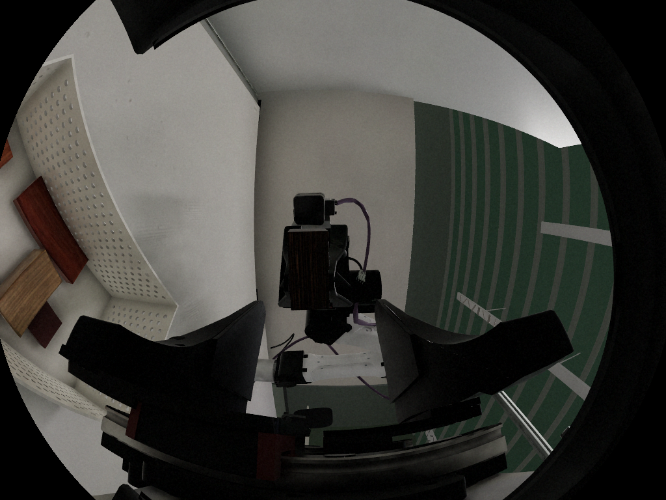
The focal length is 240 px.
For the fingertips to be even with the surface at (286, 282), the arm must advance 0.04 m.
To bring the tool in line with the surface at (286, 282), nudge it left.
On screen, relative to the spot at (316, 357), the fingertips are higher.
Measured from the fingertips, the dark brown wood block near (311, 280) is 0.03 m away.
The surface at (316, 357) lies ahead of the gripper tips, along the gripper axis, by 0.12 m.
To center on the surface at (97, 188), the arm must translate left.
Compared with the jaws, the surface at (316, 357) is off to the left.
